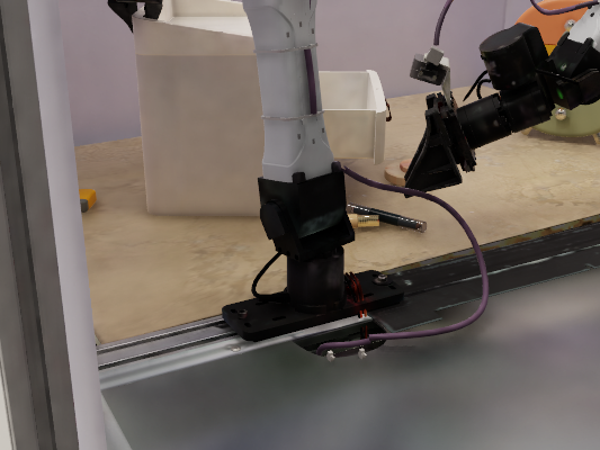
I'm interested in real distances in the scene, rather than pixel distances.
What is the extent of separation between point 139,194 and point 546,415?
0.751 m

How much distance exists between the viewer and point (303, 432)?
749 mm

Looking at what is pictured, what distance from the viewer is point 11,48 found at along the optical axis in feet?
1.551

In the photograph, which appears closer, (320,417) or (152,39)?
(320,417)

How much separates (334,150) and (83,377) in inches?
26.15

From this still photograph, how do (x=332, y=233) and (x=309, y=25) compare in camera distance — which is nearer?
(x=309, y=25)

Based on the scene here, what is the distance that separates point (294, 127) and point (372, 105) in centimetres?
47.5

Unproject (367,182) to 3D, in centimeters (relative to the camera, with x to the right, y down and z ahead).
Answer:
(7.2, -4.5, 92.3)

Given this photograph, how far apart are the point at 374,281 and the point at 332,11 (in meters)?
0.902

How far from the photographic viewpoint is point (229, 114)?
1.172 meters

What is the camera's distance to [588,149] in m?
1.515

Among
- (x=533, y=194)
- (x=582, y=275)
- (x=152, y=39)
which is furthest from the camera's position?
(x=533, y=194)

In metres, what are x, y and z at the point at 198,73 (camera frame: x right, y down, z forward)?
(-0.135, -0.202, 1.152)

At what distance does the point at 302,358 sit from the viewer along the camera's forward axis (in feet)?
2.830

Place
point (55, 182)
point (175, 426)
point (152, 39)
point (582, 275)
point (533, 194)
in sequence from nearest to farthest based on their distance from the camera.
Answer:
1. point (55, 182)
2. point (175, 426)
3. point (582, 275)
4. point (152, 39)
5. point (533, 194)

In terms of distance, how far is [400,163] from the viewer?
1376mm

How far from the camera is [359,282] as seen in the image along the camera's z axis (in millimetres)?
953

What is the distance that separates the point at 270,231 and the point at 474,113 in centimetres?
33.7

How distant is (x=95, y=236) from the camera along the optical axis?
1.165 meters

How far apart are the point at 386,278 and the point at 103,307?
1.063ft

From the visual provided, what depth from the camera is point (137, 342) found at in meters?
0.910

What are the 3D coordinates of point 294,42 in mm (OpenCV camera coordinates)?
(-6, -181, 852)

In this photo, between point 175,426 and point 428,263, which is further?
point 428,263
